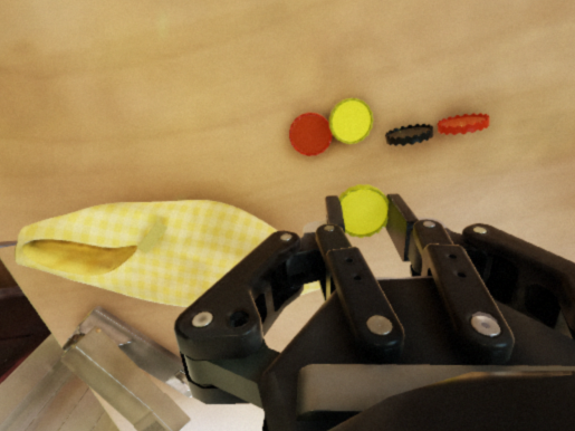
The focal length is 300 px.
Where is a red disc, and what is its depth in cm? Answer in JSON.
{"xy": [314, 125], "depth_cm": 21.4}
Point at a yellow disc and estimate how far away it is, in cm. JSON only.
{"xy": [372, 213], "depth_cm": 16.9}
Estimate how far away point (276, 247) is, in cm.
11.4
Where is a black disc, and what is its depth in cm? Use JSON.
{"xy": [419, 130], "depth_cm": 20.5}
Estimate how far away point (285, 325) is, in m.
0.293
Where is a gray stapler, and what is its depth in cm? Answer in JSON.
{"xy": [122, 347], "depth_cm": 29.8}
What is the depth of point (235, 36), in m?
0.197
